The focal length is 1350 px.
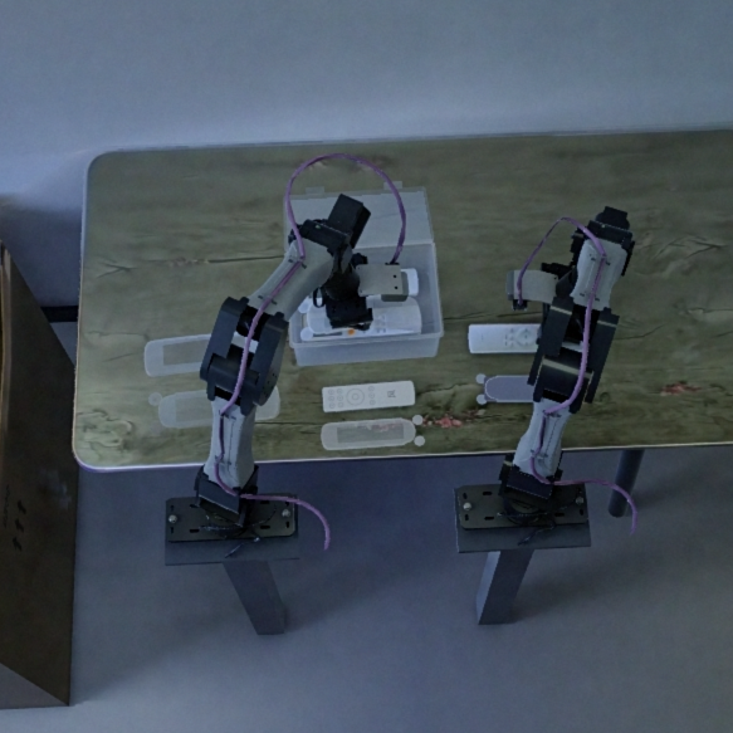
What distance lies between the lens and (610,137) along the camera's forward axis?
2404 mm

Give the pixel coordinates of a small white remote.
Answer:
(379, 396)

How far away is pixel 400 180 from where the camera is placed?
7.802 ft

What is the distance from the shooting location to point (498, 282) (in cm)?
230.2

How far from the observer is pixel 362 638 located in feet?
9.247

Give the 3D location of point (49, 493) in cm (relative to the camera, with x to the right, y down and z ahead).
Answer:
(-62.7, 25.1, 268.3)

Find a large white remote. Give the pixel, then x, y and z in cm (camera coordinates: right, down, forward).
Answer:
(524, 335), at (26.4, -5.2, 224.5)

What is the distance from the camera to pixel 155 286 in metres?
2.309

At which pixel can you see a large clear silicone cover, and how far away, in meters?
[187, 413], 2.221 meters

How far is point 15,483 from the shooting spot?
2.432m

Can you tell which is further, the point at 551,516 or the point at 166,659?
the point at 166,659

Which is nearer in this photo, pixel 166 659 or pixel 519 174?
pixel 519 174

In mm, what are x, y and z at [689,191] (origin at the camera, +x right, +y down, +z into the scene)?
(568, -307, 2362)

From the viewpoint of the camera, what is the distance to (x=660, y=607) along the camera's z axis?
2.832 m

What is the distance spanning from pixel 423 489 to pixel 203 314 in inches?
33.09

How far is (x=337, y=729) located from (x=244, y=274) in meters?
1.008

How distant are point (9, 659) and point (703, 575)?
1.429 metres

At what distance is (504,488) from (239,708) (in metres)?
1.006

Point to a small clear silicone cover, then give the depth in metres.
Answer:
(347, 435), 2.203 metres

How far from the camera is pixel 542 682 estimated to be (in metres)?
2.779

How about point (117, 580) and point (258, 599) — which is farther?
point (117, 580)
